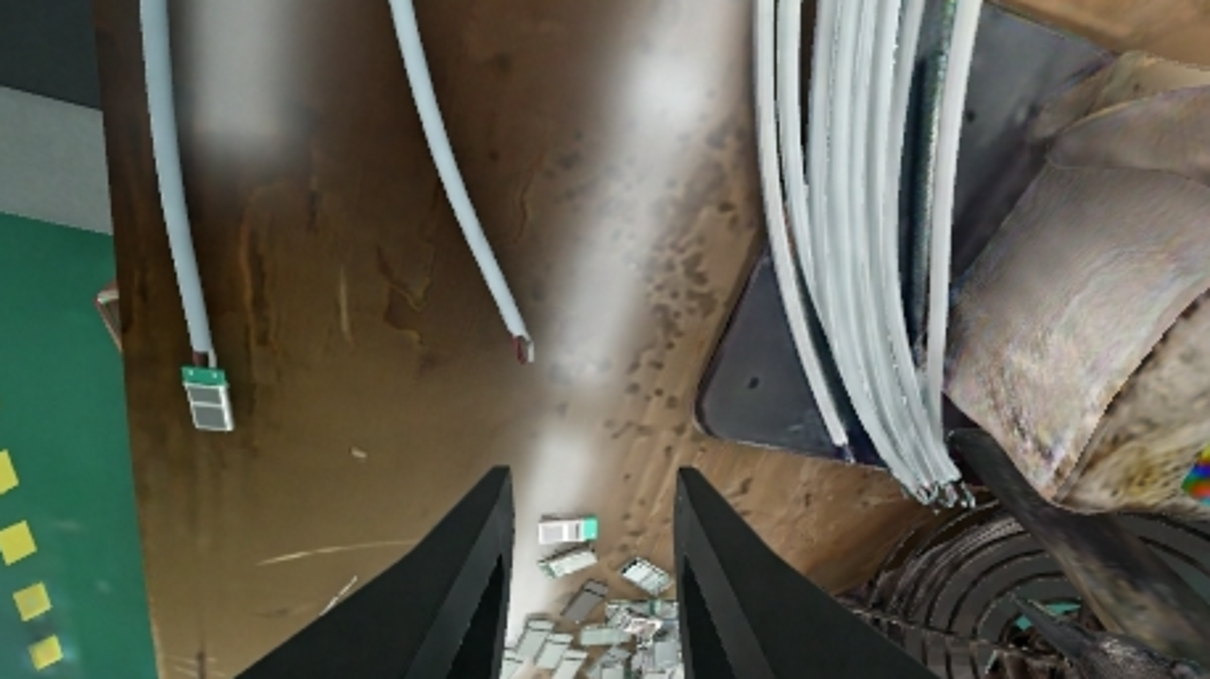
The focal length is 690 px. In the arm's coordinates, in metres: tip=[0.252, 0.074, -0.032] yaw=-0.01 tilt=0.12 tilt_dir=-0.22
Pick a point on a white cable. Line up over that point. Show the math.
White cable: pixel (173, 196)
Where the gripper would land: (569, 336)
Gap right in the picture ≈ -0.072 m
Gap up in the picture ≈ 0.038 m
Picture right, in the arm's axes = (cos(yaw), sin(yaw)) = (cos(-0.01), sin(-0.01)) = (1.000, -0.010)
Picture up, in the arm's axes = (-sin(yaw), cos(yaw)) = (0.010, 1.000)
Move = gap right · picture right + gap up · picture up = -0.072 · (1.000, -0.010) + 0.038 · (0.010, 1.000) = (-0.072, 0.039) m
Goal = tip + move = (0.252, 0.074) + (-0.072, 0.039) = (0.180, 0.113) m
Distance to move = √((-0.072)² + 0.039²) = 0.082 m
Lined up already (within 0.02 m)? 0.082 ≥ 0.02, so no
